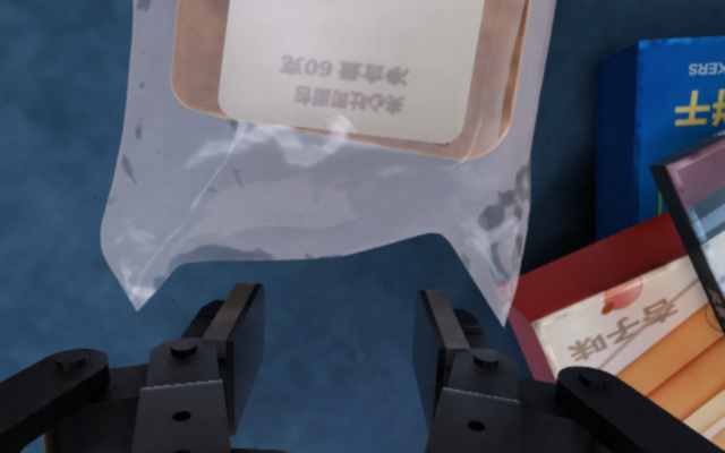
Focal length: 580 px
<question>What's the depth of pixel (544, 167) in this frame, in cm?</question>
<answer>30.4 centimeters</answer>
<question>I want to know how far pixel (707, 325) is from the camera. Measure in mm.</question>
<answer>210 millimeters</answer>
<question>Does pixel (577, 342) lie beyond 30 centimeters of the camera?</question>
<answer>no</answer>
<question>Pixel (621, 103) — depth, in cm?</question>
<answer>27.0 centimeters</answer>
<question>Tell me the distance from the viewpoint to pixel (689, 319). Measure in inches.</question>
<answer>8.2 inches</answer>
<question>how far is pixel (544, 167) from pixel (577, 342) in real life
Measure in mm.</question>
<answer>120 millimeters</answer>
